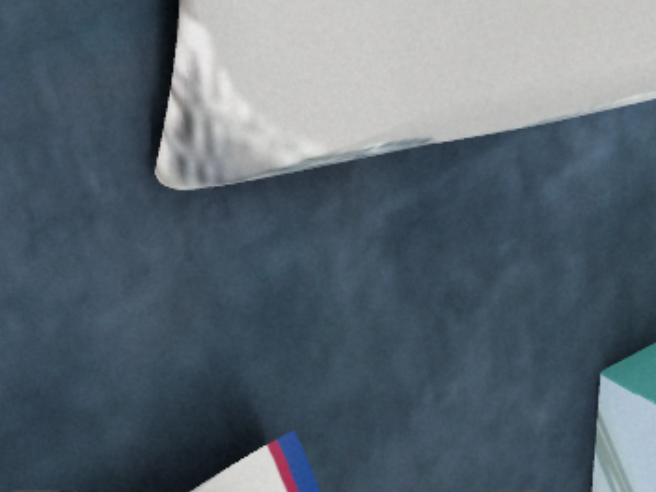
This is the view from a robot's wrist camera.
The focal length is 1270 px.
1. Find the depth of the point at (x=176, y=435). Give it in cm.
I'd estimate 28.3 centimeters.
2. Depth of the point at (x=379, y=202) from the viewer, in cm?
Close to 29.5 centimeters.
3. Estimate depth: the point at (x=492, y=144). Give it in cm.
Around 31.0 centimeters.
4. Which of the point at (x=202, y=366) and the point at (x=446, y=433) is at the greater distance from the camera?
The point at (x=446, y=433) sits farther back.
